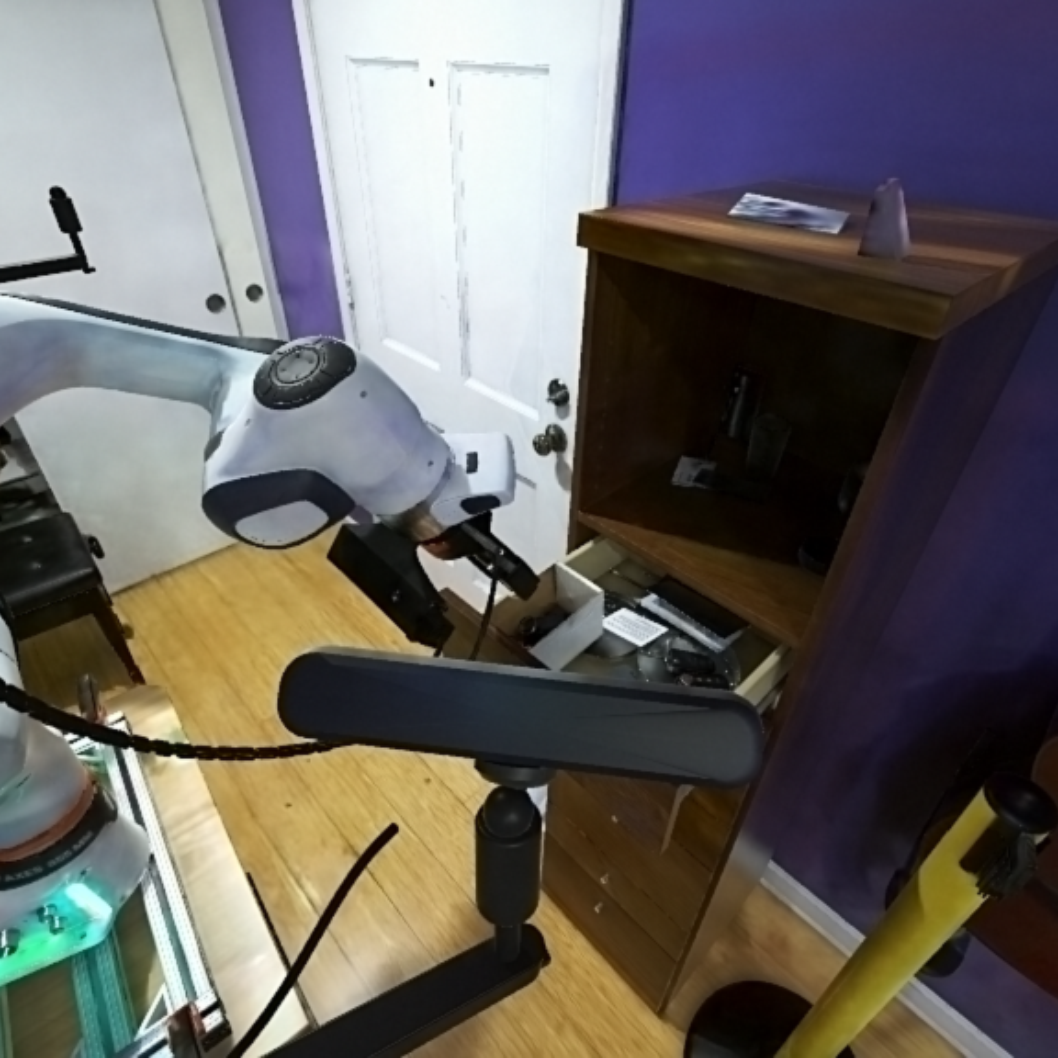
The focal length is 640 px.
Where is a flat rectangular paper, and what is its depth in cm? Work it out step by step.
Position in the image: (761, 213)
Opposite edges: (736, 205), (847, 222)
Span in pixels = sqrt((847 - 736)^2 + (222 - 205)^2) = 112 px
True span ≈ 11.2 cm
Distance = focal length * true span / span in pixels = 640 * 11.2 / 112 = 64.0 cm
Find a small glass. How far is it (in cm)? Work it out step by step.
Position in the image: (770, 450)
Opposite edges: (762, 479), (773, 415)
Span in pixels = sqrt((773 - 762)^2 + (479 - 415)^2) = 65 px
True span ≈ 9.6 cm
Distance = focal length * true span / span in pixels = 640 * 9.6 / 65 = 94.5 cm
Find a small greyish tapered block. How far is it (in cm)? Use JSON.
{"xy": [888, 230], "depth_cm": 52.5}
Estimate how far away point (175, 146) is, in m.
1.85
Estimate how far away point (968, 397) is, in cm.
66.8
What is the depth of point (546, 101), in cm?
114.8
